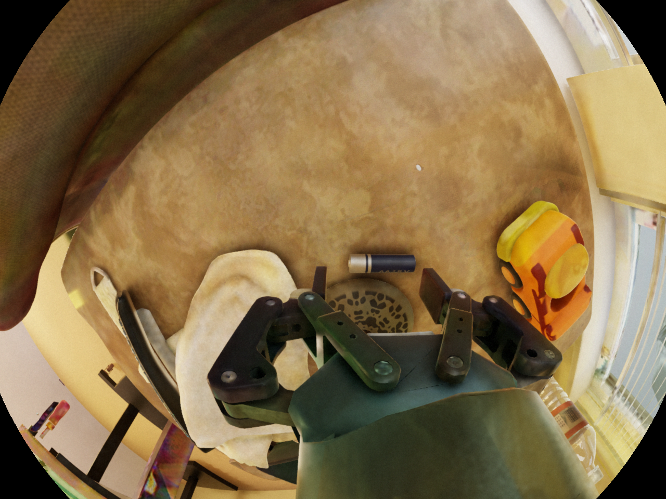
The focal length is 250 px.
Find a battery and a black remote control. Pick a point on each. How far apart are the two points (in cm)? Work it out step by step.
Battery: pixel (371, 262), depth ≈ 17.8 cm
Black remote control: pixel (145, 351), depth ≈ 18.1 cm
Difference in the image plane ≈ 22.8 cm
Depth difference = 18.1 - 17.8 = 0.3 cm
Total distance = sqrt(difference in the image plane^2 + depth difference^2) = sqrt(22.8^2 + 0.3^2) = 22.8 cm
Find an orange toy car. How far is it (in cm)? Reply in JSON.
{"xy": [551, 247], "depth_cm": 13.8}
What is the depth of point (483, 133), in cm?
16.1
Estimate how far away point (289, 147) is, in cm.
16.7
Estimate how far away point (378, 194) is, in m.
0.177
